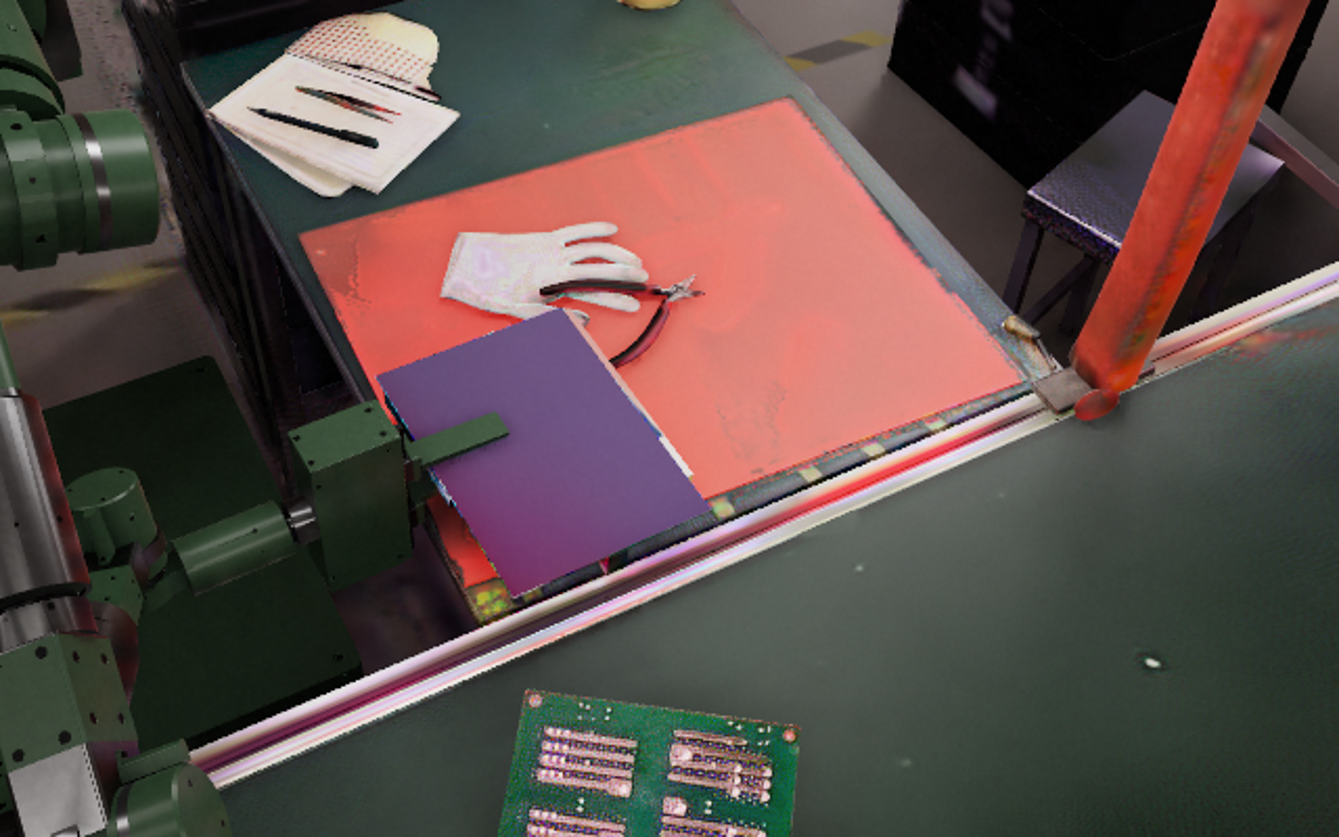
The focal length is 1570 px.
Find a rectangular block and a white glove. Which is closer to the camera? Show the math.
Rectangular block: at (524, 501), depth ≈ 118.5 cm
White glove: at (475, 266), depth ≈ 141.5 cm
Comparison: 118.5 < 141.5
Closer: rectangular block
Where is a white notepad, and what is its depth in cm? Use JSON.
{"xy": [316, 162], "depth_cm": 149.9}
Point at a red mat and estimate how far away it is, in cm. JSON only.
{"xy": [731, 367], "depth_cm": 136.3}
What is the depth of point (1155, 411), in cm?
136.0
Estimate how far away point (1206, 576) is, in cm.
124.9
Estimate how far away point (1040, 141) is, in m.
2.55
